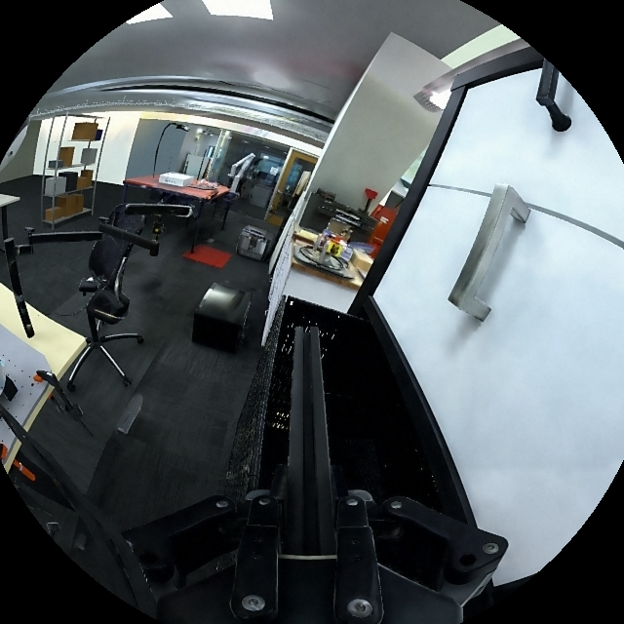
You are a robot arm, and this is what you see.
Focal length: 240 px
Along the viewing direction, how far away is the black box at (214, 321)? Round it. Answer in a sentence. Looking through the camera, the black box at (214, 321) is about 164 centimetres away.
Let me check the distance from the office chair at (99, 268) to the slotted rail at (307, 508). Round it. Answer in a sentence. The office chair at (99, 268) and the slotted rail at (307, 508) are 147 centimetres apart.
Looking at this photo, would you say the office chair at (99, 268) is nearer to the camera than the slotted rail at (307, 508)? Yes or no? No
Point (349, 389) or point (560, 408), which one's closer? Answer in a sentence. Looking at point (560, 408) and point (349, 389), what sits nearer the lens is point (560, 408).
Is point (438, 174) further away from the camera than point (546, 213)? Yes or no? Yes
Work out how far point (414, 531) is from the camera's viewpoint. Round it. Answer in a sentence. The camera is separated from point (414, 531) by 6 centimetres.
Tell me the distance from the viewpoint to point (553, 265). Round it. Answer in a sentence. The depth of point (553, 265) is 8 centimetres.
